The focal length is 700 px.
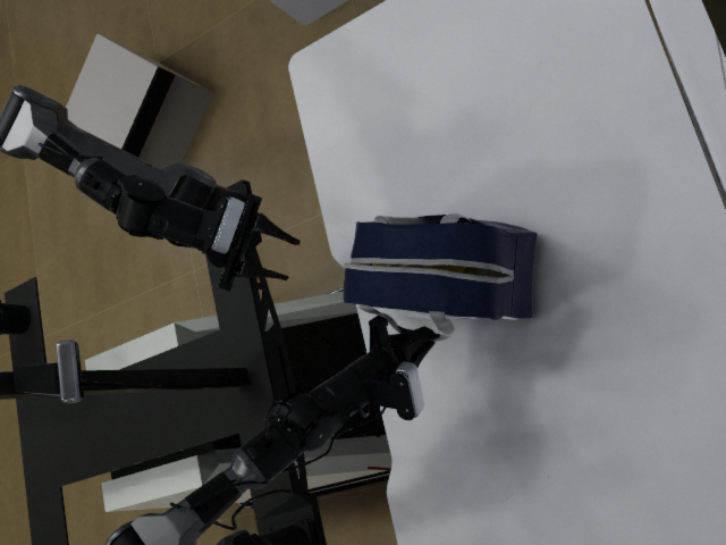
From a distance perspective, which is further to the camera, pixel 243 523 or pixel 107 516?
pixel 107 516

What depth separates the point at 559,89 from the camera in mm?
1046

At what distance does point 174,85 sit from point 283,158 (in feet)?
1.461

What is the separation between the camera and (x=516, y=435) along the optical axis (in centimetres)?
102.3

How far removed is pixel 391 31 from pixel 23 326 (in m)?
1.089

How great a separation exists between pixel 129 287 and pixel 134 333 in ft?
0.561

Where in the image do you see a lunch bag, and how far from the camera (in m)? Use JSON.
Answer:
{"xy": [371, 279], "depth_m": 0.954}

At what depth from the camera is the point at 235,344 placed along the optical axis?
1328 millimetres

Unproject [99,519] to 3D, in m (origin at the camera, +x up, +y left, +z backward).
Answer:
(-0.895, 0.957, -2.532)

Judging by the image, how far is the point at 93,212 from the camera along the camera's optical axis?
272.9 centimetres

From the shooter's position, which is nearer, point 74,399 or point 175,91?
point 74,399

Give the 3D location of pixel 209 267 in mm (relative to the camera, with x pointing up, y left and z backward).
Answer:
(10, 304, -1383)

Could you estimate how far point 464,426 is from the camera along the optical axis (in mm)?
1065

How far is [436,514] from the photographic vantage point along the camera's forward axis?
1073mm

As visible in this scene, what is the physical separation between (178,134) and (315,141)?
1.317m

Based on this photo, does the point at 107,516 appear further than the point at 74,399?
Yes

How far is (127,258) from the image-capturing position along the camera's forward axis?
2.603m

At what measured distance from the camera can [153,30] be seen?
2664 millimetres
